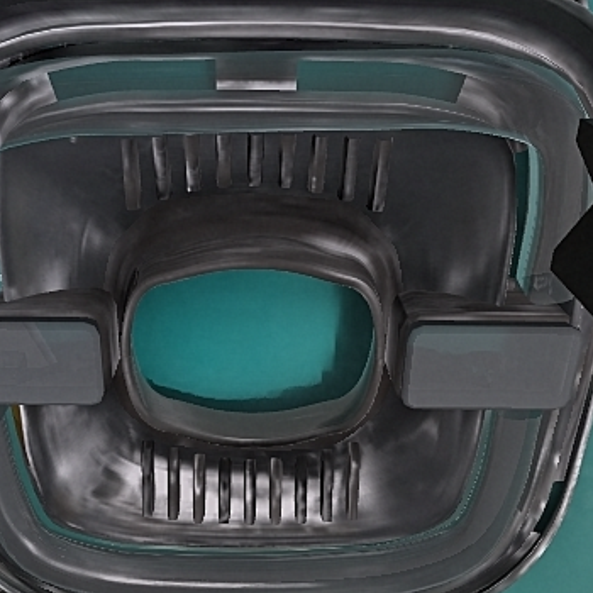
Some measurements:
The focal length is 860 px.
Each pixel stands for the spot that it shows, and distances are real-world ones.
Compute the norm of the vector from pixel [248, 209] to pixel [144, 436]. 1.9 inches
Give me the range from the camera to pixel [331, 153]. 5.7 inches
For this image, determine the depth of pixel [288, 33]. 4.9 inches
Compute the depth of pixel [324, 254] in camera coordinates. 5.9 inches
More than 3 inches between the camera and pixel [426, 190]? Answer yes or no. yes
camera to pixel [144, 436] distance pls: 6.5 inches
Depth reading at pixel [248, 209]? 5.9 inches
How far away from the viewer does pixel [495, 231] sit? 5.8 inches
